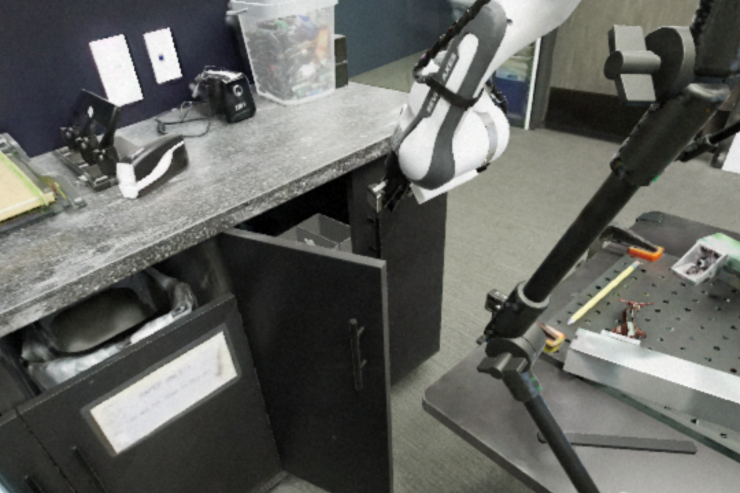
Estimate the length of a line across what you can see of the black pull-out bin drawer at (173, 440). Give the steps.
True size: about 40.4 cm
Endpoints: (78, 492), (261, 393)
Size in pixels = sqrt((261 - 78)^2 + (492 - 393)^2) = 208 px
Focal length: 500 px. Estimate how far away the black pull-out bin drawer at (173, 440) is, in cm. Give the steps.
Distance = focal length * true size / size in pixels = 500 * 40.4 / 208 = 97.1 cm
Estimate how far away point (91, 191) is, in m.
0.98
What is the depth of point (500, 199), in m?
2.47
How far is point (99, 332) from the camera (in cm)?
126.3
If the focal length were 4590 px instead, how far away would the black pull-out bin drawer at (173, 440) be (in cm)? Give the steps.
Distance = focal length * true size / size in pixels = 4590 * 40.4 / 208 = 891.5 cm
